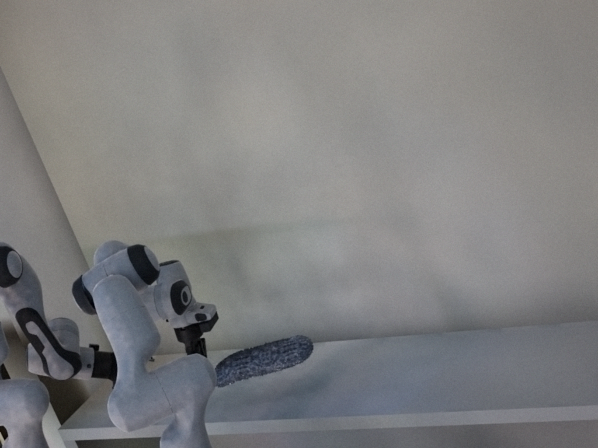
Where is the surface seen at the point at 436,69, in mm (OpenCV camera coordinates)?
(339, -383, 3502)

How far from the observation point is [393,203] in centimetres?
374.9

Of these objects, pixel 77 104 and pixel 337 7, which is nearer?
pixel 337 7

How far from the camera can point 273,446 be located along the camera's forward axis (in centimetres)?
439.5

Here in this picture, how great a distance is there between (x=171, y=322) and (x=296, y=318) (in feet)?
1.391

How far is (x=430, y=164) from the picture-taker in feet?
11.940

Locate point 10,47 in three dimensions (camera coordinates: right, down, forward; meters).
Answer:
(-0.832, -0.509, 4.089)

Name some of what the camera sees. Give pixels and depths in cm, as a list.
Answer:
- grey duster (245, 360): 381.0 cm

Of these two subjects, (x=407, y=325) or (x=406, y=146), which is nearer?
(x=406, y=146)

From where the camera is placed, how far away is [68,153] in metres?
4.182

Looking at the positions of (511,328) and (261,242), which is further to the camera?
(261,242)

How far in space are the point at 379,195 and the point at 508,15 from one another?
0.648 meters

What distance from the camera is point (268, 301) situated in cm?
410.6

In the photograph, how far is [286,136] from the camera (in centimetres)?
380.1

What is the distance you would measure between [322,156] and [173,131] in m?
0.460

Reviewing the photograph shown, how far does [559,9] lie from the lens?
3285 millimetres

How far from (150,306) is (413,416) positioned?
74.5 cm

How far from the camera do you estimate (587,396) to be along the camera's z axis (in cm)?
331.5
